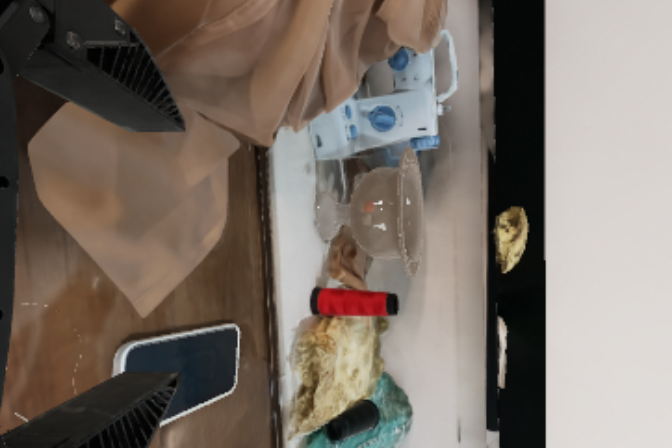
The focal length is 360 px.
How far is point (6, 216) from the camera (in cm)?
6.8
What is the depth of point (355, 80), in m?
0.443
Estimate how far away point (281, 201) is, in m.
0.480
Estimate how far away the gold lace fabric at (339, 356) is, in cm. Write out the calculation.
Physical size ≈ 14.3 cm
Edges: (338, 414), (341, 316)
Size in the image = √((341 − 338)² + (414 − 316)²) = 98 px
Depth = focal length × physical size / size in the image = 360 × 14.3 / 98 = 52.5 cm
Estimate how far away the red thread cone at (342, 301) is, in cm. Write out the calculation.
Physical size ≈ 13.2 cm
Edges: (310, 301), (399, 301)
Size in the image = 399 − 310 = 89 px
Depth = focal length × physical size / size in the image = 360 × 13.2 / 89 = 53.4 cm
